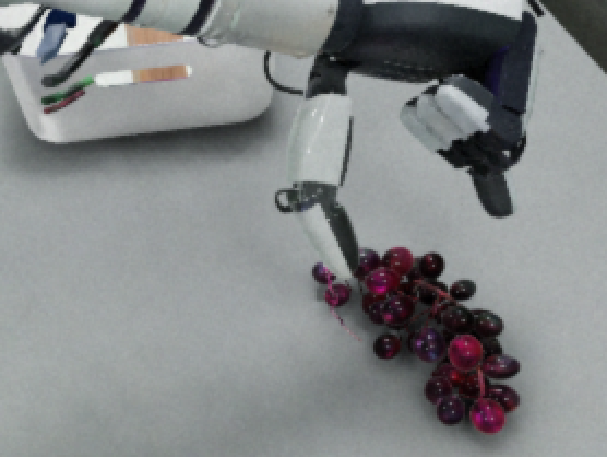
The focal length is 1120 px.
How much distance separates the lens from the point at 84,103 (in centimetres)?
84.7

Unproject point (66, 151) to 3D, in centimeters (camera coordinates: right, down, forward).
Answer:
(-18.7, -6.0, 87.2)

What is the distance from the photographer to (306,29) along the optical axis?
56.8 cm

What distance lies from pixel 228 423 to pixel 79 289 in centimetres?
15.9

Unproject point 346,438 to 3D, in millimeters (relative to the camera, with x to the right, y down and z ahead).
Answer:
(25, 123, 654)

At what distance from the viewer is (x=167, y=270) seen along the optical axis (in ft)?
2.52

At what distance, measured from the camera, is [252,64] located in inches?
33.46

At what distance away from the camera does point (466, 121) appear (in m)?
0.59

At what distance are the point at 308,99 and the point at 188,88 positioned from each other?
0.26 meters

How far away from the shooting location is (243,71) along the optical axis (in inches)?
33.47

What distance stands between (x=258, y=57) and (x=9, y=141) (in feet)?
0.69

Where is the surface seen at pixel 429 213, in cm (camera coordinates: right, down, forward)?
(8.8, -1.0, 80.7)

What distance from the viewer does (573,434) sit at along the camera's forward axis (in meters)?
0.66

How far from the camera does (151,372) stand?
2.279 ft

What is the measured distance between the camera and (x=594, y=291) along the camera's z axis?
0.74 meters
